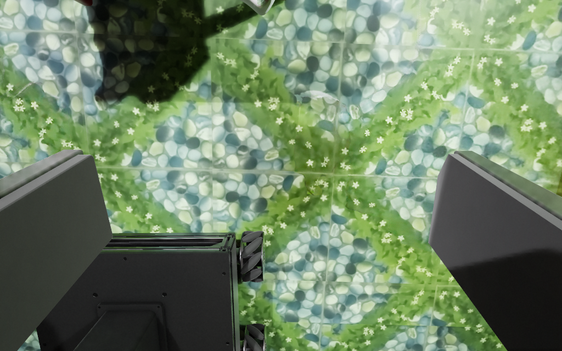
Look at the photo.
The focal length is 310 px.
Can you see whether point column 306, row 75 or point column 520, row 193 is farther from the camera?
Point column 306, row 75.

Estimate depth: point column 4, row 1.
925 millimeters.

Is point column 451, row 112 less than 700 millimeters away from where the picture was taken?
No.

Point column 275, row 147 — depth?
1026 millimeters.

